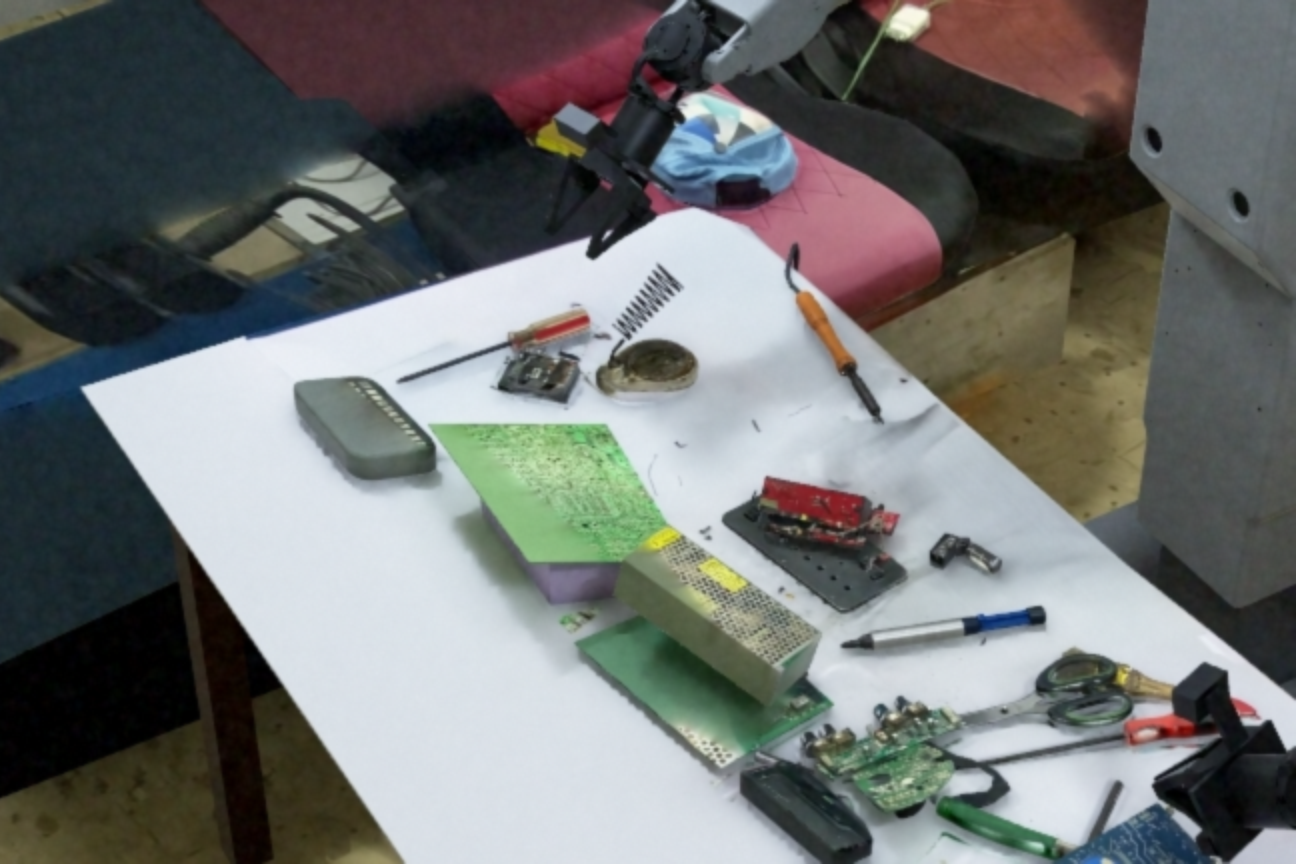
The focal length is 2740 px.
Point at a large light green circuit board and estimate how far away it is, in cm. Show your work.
Position in the image: (541, 513)
Edges: (495, 527), (621, 448)
Apparent size = sqrt((621 - 495)^2 + (527 - 448)^2) = 149 px
Physical size ≈ 14.8 cm
Depth = focal length * physical size / apparent size = 2740 * 14.8 / 149 = 272.2 cm
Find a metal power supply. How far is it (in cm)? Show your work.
Position in the image: (789, 647)
Edges: (632, 552), (801, 674)
Apparent size = sqrt((801 - 632)^2 + (674 - 552)^2) = 208 px
Physical size ≈ 18.2 cm
Depth = focal length * physical size / apparent size = 2740 * 18.2 / 208 = 239.8 cm
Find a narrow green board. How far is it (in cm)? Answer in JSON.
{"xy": [909, 735], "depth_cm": 234.5}
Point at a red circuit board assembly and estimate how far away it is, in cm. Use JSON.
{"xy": [785, 507], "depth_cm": 253.7}
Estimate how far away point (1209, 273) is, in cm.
257.4
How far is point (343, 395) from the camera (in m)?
2.70
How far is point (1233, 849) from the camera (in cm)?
210.6
